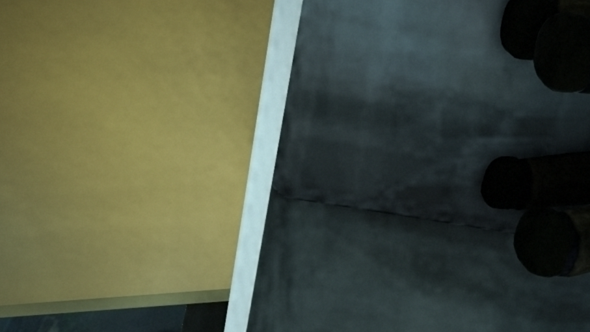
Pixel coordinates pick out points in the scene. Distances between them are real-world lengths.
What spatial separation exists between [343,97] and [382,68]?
0.021 m

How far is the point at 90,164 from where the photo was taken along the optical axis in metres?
0.309

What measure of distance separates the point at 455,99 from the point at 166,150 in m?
0.134

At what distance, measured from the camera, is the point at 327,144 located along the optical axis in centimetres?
30.3

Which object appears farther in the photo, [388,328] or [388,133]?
[388,133]

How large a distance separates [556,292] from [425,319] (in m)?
0.070

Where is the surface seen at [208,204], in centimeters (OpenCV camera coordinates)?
(-4.2, 1.9, 31.9)

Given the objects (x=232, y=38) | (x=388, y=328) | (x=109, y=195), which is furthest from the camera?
(x=109, y=195)

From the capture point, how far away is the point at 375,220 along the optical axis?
30.7 centimetres

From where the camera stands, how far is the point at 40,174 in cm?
31.1

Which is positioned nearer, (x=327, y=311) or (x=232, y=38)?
(x=327, y=311)

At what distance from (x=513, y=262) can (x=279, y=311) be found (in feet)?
0.395

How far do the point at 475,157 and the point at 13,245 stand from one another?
0.230 m

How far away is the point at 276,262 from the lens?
0.263m

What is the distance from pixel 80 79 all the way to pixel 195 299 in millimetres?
127

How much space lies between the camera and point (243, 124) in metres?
0.302

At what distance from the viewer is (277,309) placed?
239 mm

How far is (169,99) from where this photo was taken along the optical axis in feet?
0.972

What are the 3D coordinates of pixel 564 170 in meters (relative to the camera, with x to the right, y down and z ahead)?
(0.122, 0.002, 0.299)

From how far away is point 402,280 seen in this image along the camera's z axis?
10.66 inches

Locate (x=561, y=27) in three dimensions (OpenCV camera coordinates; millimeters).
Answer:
(92, -48, 228)

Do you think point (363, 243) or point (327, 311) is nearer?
point (327, 311)

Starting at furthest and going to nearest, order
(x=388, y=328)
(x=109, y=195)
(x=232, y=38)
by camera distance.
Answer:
(x=109, y=195), (x=232, y=38), (x=388, y=328)
